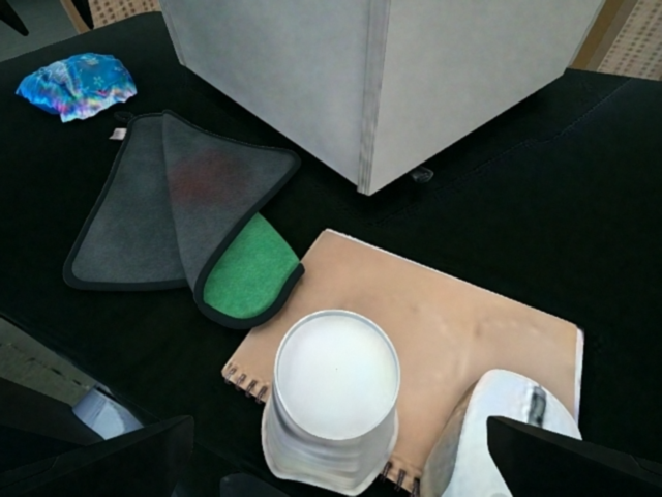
Estimate how far the point at 163,262 sits to the left or right of the gripper tips. I need it in m. Positive means right. Answer: -0.15
Estimate how far the point at 104,233 sits to the left or right of the gripper tips. I need it in m. Positive means right. Answer: -0.21
Estimate how far the grey cloth seen at 205,243 sits to the left or right of the gripper tips. I need it in m. Count right as positive. Answer: -0.11
